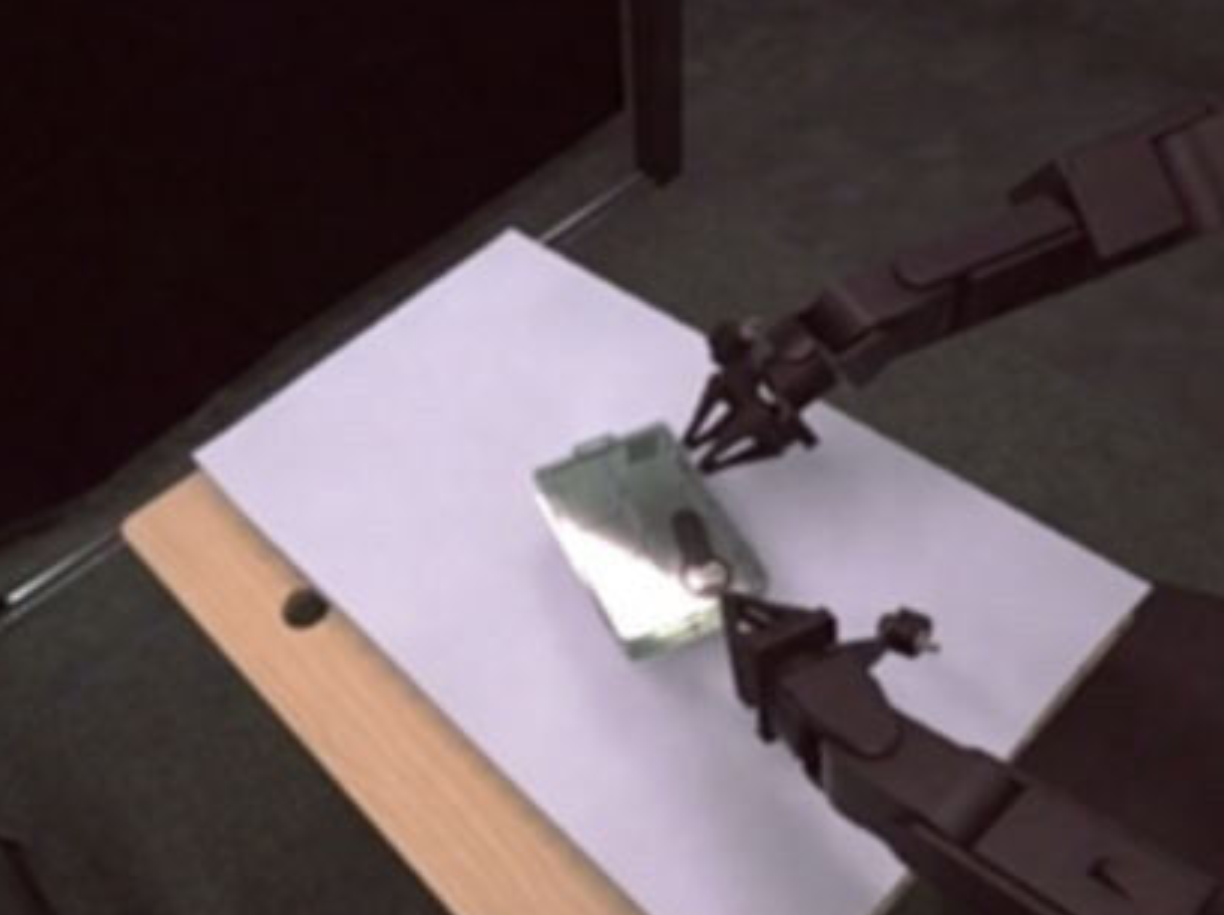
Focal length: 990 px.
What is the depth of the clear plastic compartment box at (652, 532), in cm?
83.5
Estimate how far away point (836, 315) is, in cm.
81.8
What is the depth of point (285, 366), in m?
2.10
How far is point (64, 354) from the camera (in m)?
1.68
